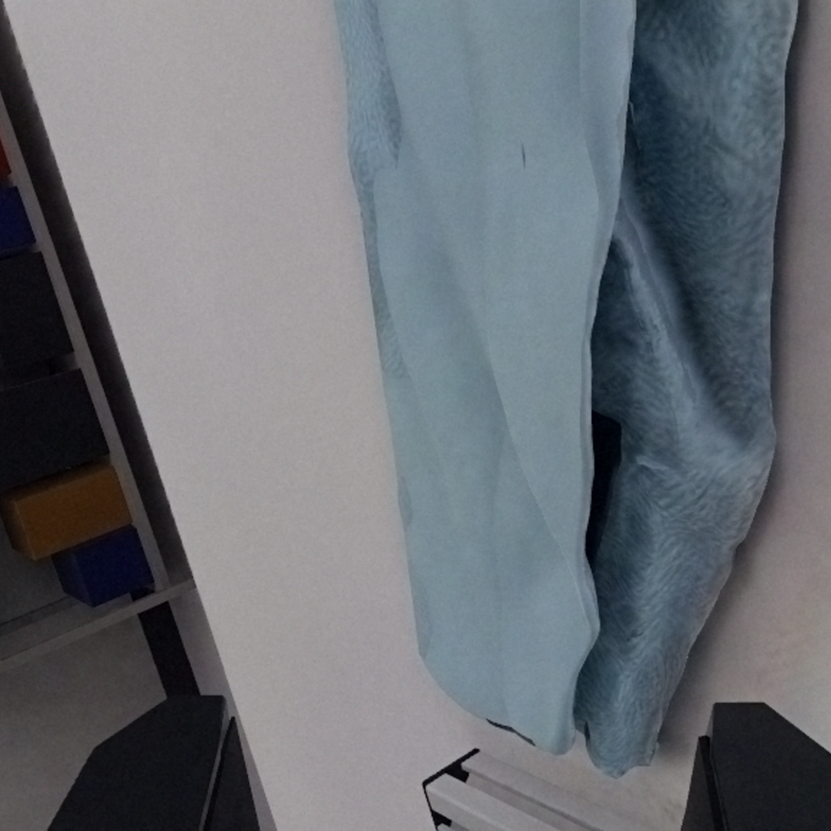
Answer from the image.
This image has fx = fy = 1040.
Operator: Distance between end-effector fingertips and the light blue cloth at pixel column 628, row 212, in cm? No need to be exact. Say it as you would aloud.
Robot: ten centimetres
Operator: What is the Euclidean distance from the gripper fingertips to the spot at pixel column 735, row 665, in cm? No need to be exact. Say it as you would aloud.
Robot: eleven centimetres
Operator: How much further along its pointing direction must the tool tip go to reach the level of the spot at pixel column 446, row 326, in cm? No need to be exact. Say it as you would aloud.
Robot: thirteen centimetres
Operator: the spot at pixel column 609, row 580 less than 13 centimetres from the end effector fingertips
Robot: yep
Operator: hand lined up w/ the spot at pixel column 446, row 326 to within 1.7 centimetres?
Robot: nope
